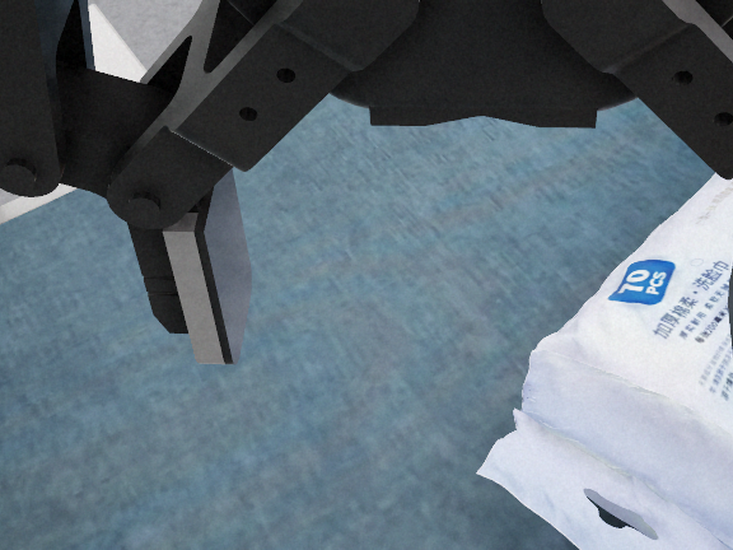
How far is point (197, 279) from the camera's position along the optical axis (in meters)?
0.218

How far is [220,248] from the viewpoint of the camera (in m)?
0.222

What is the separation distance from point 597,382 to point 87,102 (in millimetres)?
307

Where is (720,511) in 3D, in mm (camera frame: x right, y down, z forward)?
(123, 82, 475)

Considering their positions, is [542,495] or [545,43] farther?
[542,495]

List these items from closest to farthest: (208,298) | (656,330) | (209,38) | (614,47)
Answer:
(614,47) → (209,38) → (208,298) → (656,330)

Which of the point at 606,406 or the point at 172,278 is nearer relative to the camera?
the point at 172,278

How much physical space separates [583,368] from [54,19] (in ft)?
1.060

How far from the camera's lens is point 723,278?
482 millimetres

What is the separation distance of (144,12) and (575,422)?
1.549 meters

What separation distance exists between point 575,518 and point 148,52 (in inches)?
59.00

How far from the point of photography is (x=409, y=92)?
18.3 cm

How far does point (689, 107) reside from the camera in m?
0.173

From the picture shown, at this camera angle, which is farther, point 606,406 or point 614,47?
point 606,406

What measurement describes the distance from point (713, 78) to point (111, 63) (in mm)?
657

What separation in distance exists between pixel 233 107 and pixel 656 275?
33.0 cm

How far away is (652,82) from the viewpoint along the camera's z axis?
17.1cm

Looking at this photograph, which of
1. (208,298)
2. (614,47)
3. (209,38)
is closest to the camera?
(614,47)

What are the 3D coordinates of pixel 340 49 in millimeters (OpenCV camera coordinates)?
(-3, -28, 168)

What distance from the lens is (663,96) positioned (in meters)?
0.172

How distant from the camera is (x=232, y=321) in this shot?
0.232m

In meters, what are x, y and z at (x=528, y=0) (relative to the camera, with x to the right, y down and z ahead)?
(0.020, -0.034, 0.170)

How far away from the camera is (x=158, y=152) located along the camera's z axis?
0.195 meters
